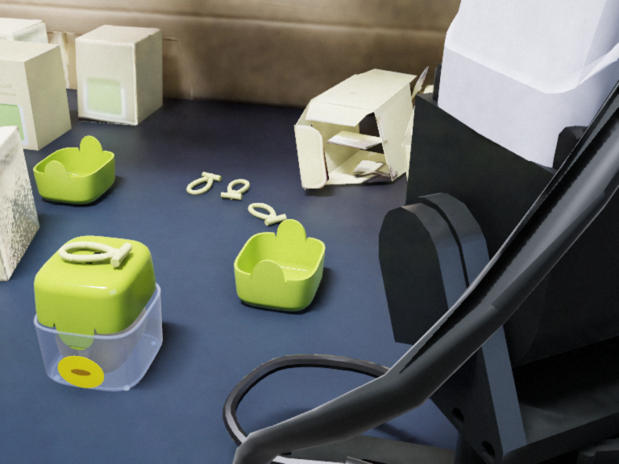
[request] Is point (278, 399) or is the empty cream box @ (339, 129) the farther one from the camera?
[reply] empty cream box @ (339, 129)
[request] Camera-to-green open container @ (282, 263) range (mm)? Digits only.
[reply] 405
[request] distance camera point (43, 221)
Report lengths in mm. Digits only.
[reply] 452
